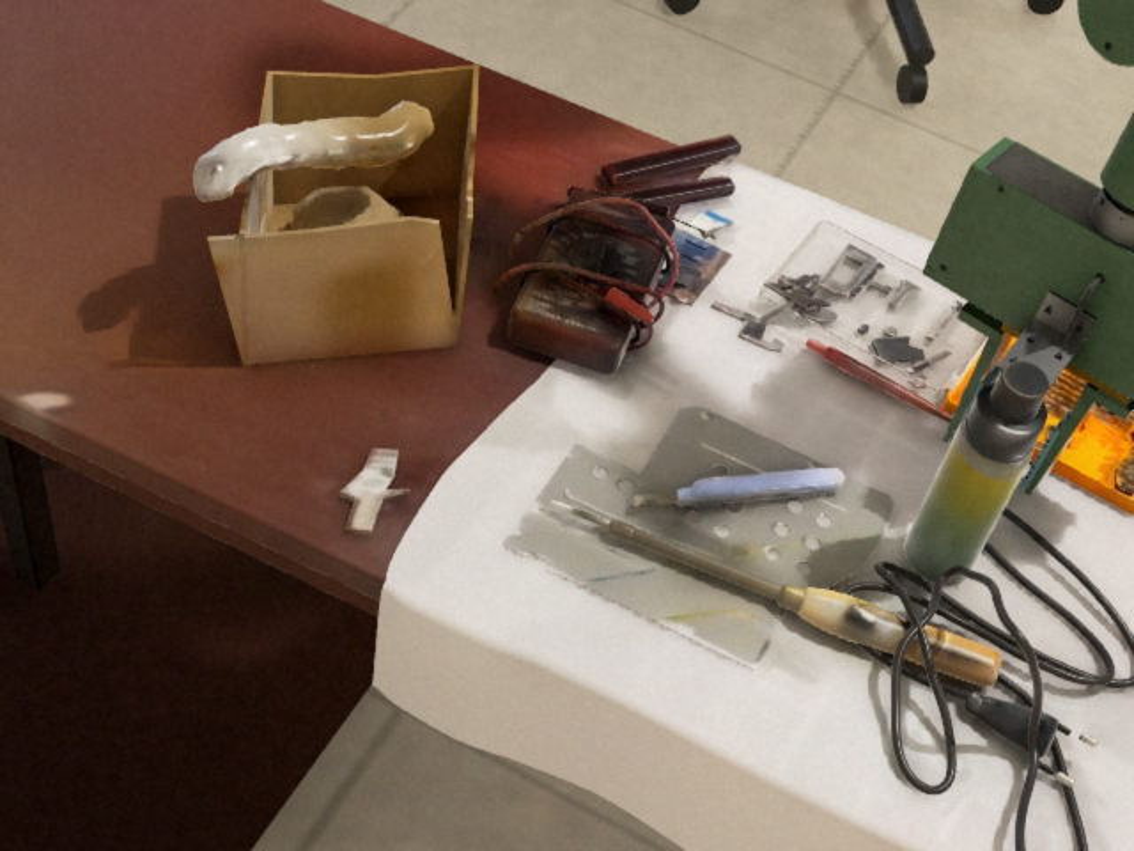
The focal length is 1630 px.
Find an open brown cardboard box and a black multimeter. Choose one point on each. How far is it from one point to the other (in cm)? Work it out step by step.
Open brown cardboard box: pixel (326, 229), depth ≈ 83.2 cm
Black multimeter: pixel (551, 309), depth ≈ 91.6 cm
Gap in the image plane ≈ 11.9 cm
Depth gap = 91.6 − 83.2 = 8.4 cm
Straight-line distance = √(gap in the image plane² + depth gap²) = √(11.9² + 8.4²) = 14.6 cm
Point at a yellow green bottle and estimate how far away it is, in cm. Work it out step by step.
Position in the image: (968, 477)
Edge pixels: (930, 488), (995, 523)
Size in pixels = √((995 − 930)² + (523 − 488)²) = 74 px
Actual size ≈ 3.6 cm
Depth = focal length × actual size / size in pixels = 1630 × 3.6 / 74 = 79.3 cm
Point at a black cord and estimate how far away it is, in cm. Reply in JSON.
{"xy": [1001, 718], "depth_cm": 79.2}
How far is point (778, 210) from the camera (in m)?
1.034
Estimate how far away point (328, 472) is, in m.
0.853
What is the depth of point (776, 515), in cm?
87.0
